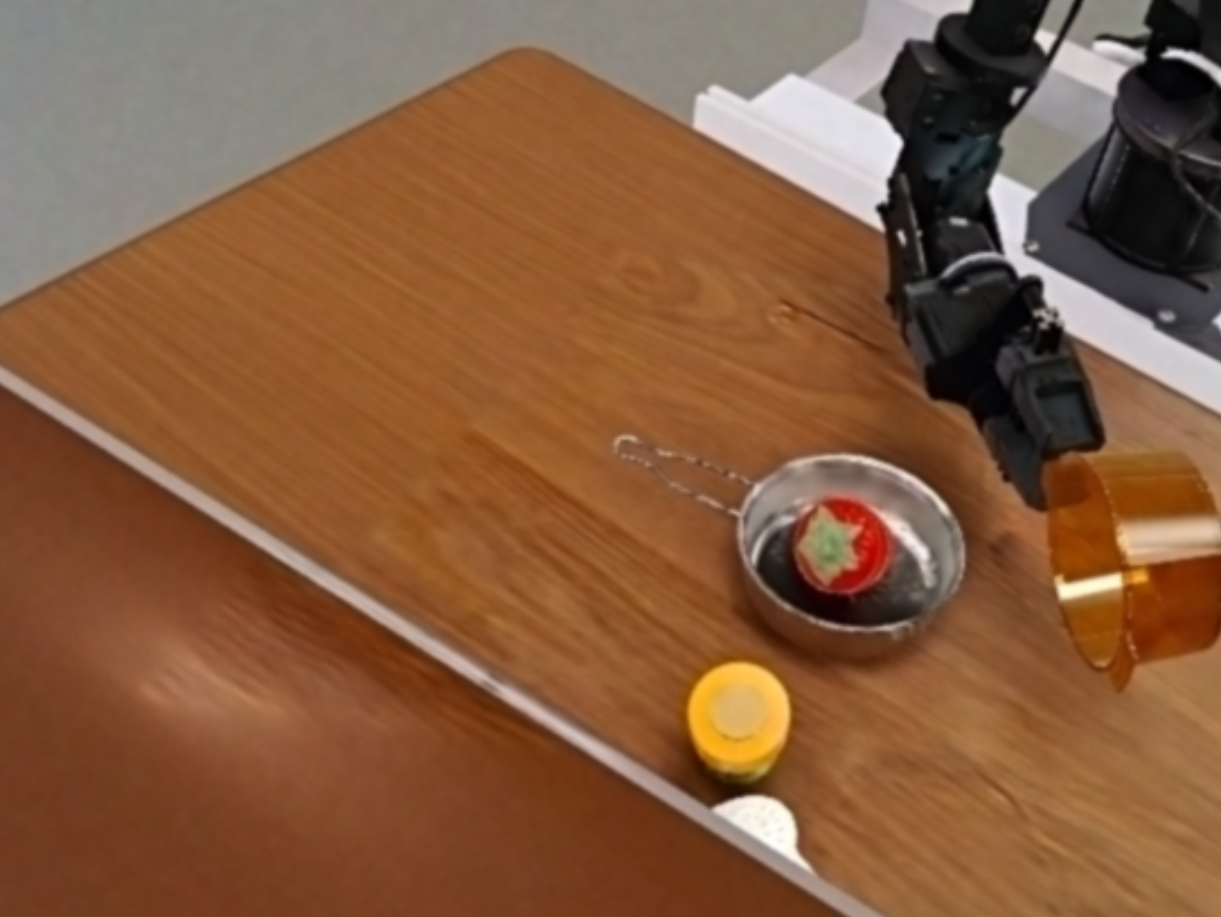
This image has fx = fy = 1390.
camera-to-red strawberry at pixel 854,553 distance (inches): 22
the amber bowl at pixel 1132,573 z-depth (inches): 19
